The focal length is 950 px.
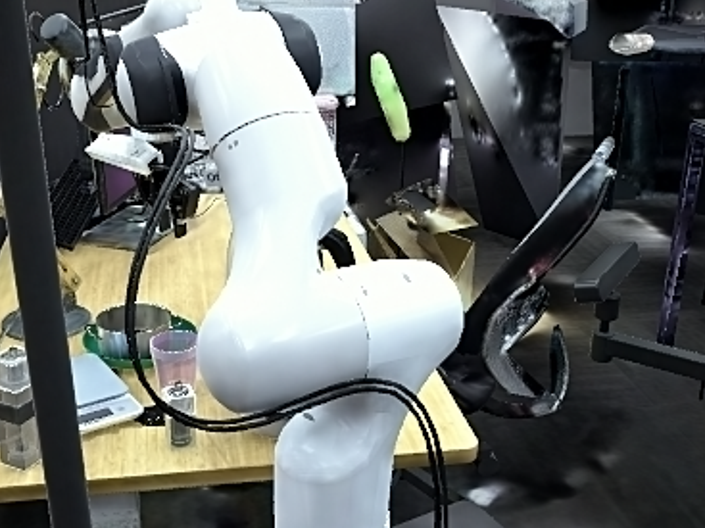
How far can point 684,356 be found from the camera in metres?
1.203

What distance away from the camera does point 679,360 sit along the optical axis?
1.204 m

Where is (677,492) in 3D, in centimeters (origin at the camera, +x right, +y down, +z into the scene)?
(88.2, 62.1, 259.7)

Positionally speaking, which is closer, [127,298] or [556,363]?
[127,298]

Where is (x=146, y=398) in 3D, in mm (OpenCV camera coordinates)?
(-305, 199, 1413)

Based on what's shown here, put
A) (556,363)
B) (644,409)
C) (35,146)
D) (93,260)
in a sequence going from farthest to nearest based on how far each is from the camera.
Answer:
1. (644,409)
2. (556,363)
3. (93,260)
4. (35,146)

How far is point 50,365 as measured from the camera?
2.029ft

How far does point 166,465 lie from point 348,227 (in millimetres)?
1004

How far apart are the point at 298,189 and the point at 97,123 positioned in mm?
586

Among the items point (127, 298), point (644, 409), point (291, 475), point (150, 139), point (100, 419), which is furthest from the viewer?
point (644, 409)

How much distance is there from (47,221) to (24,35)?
11.4 cm

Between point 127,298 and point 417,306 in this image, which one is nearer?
point 127,298

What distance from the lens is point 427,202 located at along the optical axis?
274.1 centimetres

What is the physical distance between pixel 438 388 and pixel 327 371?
2.300 feet

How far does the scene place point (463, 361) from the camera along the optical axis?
222.7 centimetres

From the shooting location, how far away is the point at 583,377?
10.518 feet

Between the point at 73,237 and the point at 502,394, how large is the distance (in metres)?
1.600

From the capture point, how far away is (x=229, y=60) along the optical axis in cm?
86.8

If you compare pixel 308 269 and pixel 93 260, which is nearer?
pixel 308 269

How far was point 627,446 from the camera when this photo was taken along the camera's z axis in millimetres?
2808

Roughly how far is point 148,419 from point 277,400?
0.626 m

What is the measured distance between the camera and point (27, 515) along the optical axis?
2.418 meters

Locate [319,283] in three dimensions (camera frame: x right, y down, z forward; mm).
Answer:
(-28, 16, 806)
